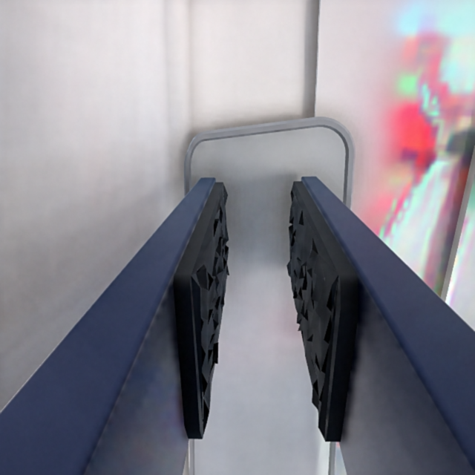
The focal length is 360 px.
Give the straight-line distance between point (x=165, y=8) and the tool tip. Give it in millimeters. 55
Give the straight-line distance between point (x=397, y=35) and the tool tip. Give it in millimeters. 56
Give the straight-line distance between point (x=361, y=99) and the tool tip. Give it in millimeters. 41
